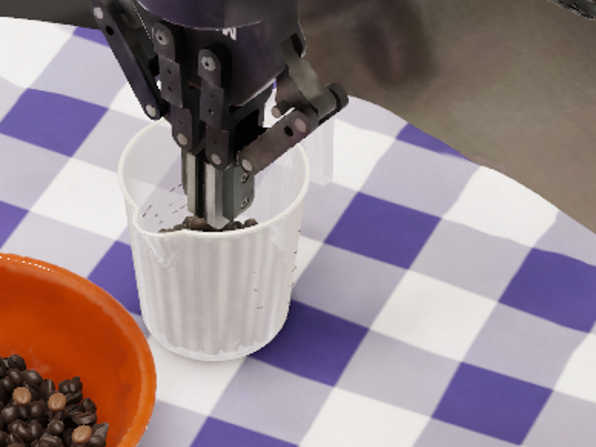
1. Please determine whether the point at (394, 415) is closer to the camera than the point at (592, 226). (yes/no)
yes
2. What is the Euclidean distance between the point at (105, 423) and the point at (5, 69) in centimetres?
Around 27 centimeters.
3. Could you estimate how far the point at (480, 57) is from the camera in centimetres?
Its depth is about 279 centimeters.
4. For this image, determine the depth of the point at (60, 258). [centimetres]
Roughly 151 centimeters from the viewpoint.
5. how far away is the point at (394, 415) from the point at (592, 226)
[centimetres]
The distance is about 121 centimeters.
